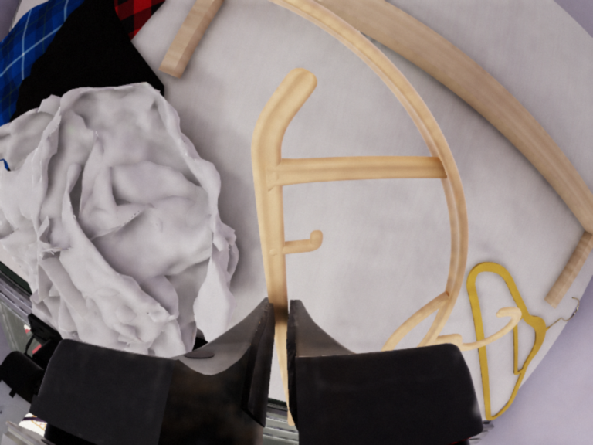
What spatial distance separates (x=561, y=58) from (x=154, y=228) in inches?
20.93

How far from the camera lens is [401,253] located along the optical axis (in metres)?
0.299

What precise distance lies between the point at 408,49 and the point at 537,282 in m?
0.360

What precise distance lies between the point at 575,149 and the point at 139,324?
0.573 m

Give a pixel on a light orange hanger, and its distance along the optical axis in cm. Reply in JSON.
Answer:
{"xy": [265, 185], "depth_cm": 8.6}

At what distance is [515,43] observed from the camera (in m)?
0.216

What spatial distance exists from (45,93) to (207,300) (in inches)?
12.27

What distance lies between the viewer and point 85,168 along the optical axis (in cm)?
19.6

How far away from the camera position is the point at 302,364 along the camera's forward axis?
0.095 ft

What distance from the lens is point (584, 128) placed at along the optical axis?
0.758 ft

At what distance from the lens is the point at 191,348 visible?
30.5 cm

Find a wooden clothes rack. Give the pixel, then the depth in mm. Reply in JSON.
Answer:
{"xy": [546, 161], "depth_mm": 228}

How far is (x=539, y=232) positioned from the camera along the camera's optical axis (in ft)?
0.915

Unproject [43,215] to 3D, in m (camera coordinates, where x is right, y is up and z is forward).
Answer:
(-0.235, 0.006, 0.189)

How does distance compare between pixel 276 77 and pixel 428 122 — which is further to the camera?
pixel 276 77

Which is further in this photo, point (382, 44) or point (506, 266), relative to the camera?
point (506, 266)

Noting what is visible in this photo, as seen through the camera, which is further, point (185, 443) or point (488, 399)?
point (488, 399)

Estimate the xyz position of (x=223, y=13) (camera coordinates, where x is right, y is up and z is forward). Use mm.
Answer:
(-77, 222, 236)

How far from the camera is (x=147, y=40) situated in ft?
0.806

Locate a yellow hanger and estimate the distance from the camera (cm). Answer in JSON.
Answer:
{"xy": [527, 318], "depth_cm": 31.1}
